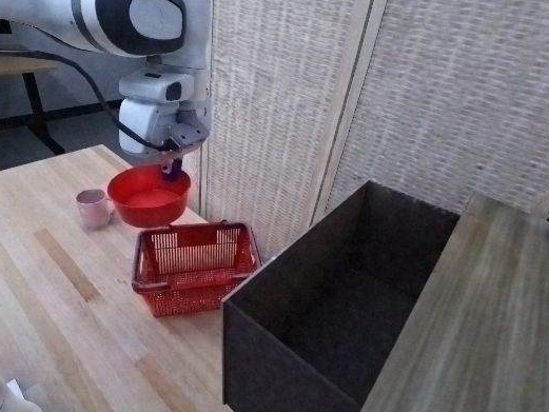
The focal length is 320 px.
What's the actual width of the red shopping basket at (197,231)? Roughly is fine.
Maybe 28 cm.
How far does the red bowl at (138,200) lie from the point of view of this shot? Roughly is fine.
Approximately 51 cm.
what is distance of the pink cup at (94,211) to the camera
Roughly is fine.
About 92 cm from the camera.
